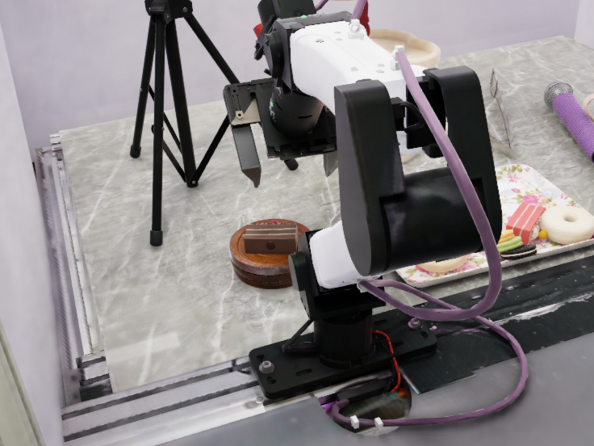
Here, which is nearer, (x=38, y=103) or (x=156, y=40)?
(x=156, y=40)

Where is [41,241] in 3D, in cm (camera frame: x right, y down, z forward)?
(-34.4, 2.4, 96.7)

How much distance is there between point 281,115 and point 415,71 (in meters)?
0.299

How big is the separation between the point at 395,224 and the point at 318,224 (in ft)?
1.883

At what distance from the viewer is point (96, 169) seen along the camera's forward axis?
1.195 metres

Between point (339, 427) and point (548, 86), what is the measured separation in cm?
83.1

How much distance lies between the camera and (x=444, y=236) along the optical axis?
0.461 m

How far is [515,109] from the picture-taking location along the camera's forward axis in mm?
1309

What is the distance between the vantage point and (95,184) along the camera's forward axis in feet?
3.780

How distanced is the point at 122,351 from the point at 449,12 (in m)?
1.069

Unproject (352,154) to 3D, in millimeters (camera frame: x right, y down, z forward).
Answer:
(35, -43, 451)

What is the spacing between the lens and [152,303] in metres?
0.894

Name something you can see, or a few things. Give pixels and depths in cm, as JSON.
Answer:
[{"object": "purple microphone", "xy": [586, 138], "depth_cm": 113.8}, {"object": "brown striped cake slice", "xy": [267, 244], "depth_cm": 90.6}, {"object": "white donut", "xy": [570, 225], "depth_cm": 93.4}]

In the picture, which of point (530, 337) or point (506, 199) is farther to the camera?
point (506, 199)

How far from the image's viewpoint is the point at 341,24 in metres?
0.617

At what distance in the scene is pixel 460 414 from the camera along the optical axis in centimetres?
69.8

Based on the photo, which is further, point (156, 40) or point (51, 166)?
point (51, 166)

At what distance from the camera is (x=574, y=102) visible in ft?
4.012
